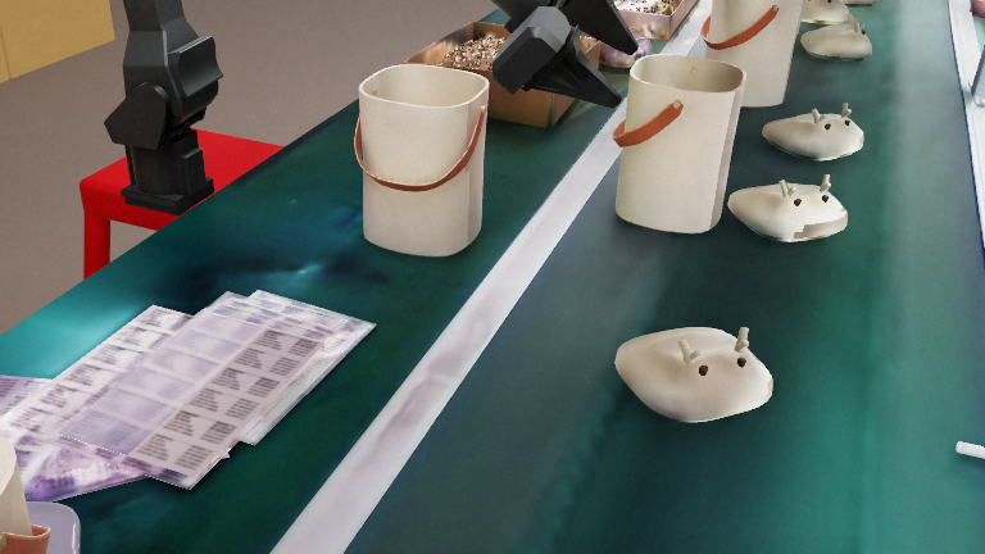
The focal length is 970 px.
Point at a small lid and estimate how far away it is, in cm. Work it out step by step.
Position in the image: (767, 217)
Opposite edges: (737, 216), (841, 204)
Size in the image = sqrt((841 - 737)**2 + (216 - 204)**2) = 105 px
True size ~ 9.8 cm
Depth = focal length * true size / size in the image = 970 * 9.8 / 105 = 90.5 cm
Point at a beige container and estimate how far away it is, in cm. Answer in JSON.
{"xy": [699, 96], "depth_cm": 86.1}
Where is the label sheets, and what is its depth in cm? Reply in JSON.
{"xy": [154, 422], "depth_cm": 64.6}
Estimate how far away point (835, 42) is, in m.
1.440
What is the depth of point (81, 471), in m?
0.608
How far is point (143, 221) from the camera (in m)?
1.648
